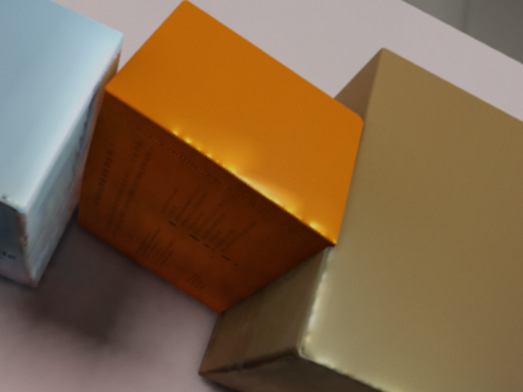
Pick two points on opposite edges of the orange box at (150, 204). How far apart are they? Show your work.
True size ≈ 20.2 cm
Opposite edges: (85, 161), (269, 282)
Apparent size = √((269 − 85)² + (282 − 161)²) = 220 px
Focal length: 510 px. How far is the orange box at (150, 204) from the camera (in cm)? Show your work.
Depth = focal length × true size ÷ apparent size = 510 × 20.2 ÷ 220 = 46.8 cm
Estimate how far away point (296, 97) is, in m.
0.41
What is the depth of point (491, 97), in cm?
90.9
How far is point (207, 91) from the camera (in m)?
0.39
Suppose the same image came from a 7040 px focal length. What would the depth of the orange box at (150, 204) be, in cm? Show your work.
Depth = focal length × true size ÷ apparent size = 7040 × 20.2 ÷ 220 = 646.4 cm
